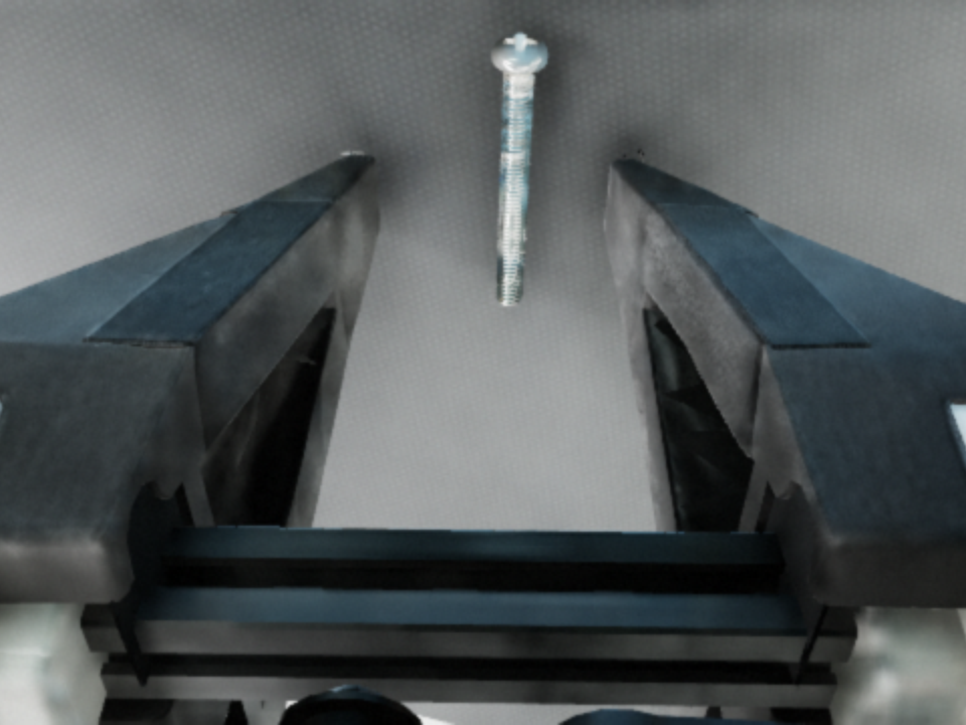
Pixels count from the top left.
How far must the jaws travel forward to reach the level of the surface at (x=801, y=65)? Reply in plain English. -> The surface at (x=801, y=65): 6 mm.
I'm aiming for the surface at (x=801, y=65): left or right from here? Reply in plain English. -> Pretty sure it's right.
